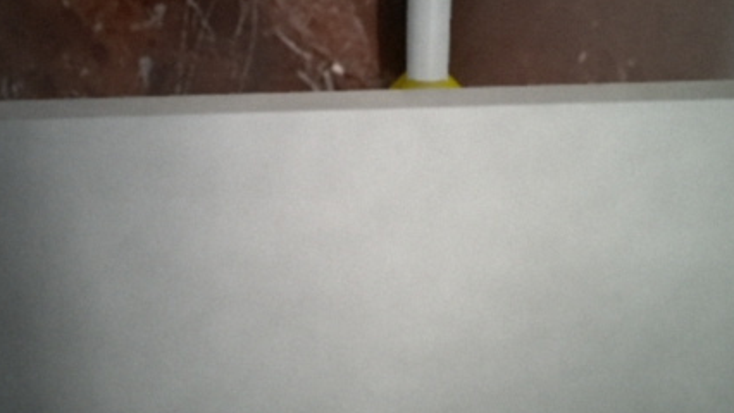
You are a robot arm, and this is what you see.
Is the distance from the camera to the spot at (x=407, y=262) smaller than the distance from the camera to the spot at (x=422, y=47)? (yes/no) Yes
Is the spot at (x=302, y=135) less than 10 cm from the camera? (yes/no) Yes
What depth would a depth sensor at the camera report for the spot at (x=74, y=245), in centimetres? That's 6.8 cm.
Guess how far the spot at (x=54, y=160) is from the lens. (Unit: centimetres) It's about 6.4 cm away.
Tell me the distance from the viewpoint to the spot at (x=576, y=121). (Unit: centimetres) About 6.2 cm.
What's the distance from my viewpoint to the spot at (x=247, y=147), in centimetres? It's roughly 6.4 cm from the lens.
